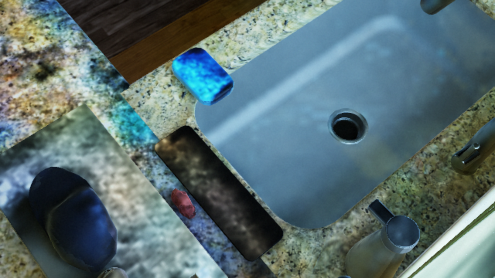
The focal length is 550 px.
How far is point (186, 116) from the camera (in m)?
1.104
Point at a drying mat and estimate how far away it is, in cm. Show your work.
Position in the image: (237, 204)
Endpoints: (170, 133), (268, 250)
Size in pixels = √((268 - 170)² + (250 - 133)²) = 153 px
Actual size ≈ 29.7 cm
Distance from the camera = focal length · actual size / size in pixels = 550 · 29.7 / 153 = 106.8 cm
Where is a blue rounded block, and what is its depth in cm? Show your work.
Position in the image: (193, 69)
Endpoints: (187, 90), (217, 62)
Size in pixels = √((217 - 187)² + (90 - 62)²) = 41 px
Actual size ≈ 8.7 cm
Distance from the camera = focal length · actual size / size in pixels = 550 · 8.7 / 41 = 116.7 cm
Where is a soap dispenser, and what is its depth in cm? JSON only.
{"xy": [373, 253], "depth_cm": 86.7}
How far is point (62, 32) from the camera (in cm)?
118.1
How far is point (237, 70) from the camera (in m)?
1.260
